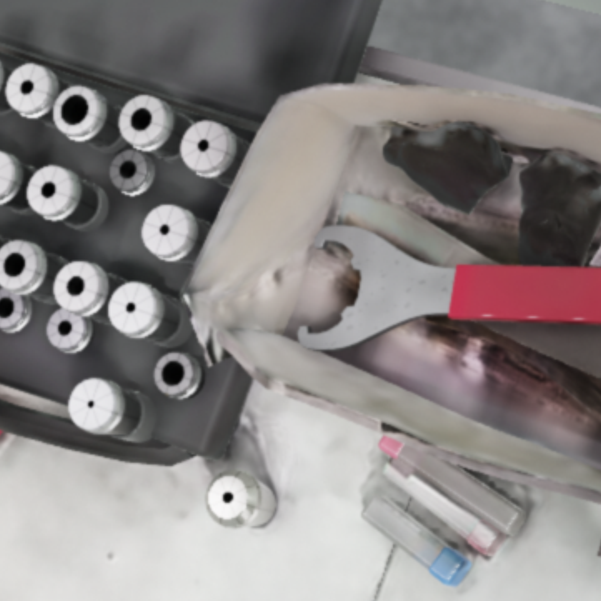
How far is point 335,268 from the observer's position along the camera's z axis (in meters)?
1.243

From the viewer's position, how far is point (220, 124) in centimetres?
121.6

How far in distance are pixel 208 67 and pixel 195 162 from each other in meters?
0.081

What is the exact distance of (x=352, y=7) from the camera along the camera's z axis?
4.057 feet

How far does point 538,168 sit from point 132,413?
0.260 m

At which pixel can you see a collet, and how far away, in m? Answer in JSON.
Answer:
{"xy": [85, 410], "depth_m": 1.204}

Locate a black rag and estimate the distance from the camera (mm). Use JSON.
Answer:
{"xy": [570, 225], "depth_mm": 1134}

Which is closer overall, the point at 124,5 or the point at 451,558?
the point at 451,558

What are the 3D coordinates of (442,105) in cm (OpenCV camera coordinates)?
(7.3, -10.1, 114.7)

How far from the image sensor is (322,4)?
124.3 cm

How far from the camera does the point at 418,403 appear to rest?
118.7 centimetres

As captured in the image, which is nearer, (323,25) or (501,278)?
(501,278)

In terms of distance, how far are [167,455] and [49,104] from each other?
8.28 inches

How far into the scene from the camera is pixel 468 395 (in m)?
1.191

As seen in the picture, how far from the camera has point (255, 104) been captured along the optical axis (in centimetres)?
124.9

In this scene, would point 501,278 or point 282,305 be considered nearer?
point 501,278

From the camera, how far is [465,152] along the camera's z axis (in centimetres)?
116.3

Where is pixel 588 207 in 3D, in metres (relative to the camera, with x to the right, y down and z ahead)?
(0.147, -0.048, 1.136)

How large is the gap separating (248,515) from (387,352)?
11.7 cm
